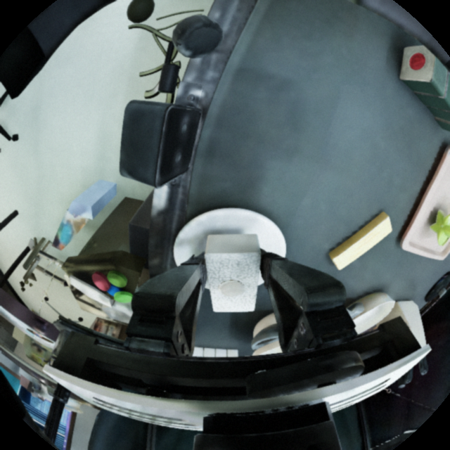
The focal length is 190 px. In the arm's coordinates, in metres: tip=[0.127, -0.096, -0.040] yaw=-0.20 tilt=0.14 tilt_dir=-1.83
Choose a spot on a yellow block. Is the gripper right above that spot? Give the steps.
Yellow block: at (371, 237)
Spot straight below the gripper: (231, 239)
Error right in the picture: about 0.143 m
Error up in the picture: about 0.004 m
Picture right, in the arm's axes = (cos(yaw), sin(yaw)) = (cos(-0.20), sin(-0.20)) = (0.980, -0.199)
Picture up, in the arm's axes = (-sin(yaw), cos(yaw)) = (0.199, 0.980)
Move = error right * picture right + error up * picture up = 0.143 * (0.980, -0.199) + 0.004 * (0.199, 0.980) = (0.141, -0.025) m
New position = tip + move = (0.127, -0.096) + (0.141, -0.025) = (0.268, -0.121) m
Length of the move = sqrt(0.141^2 + (-0.025)^2) = 0.143 m
Lined up (within 0.02 m)? 0.143 >= 0.02, so no
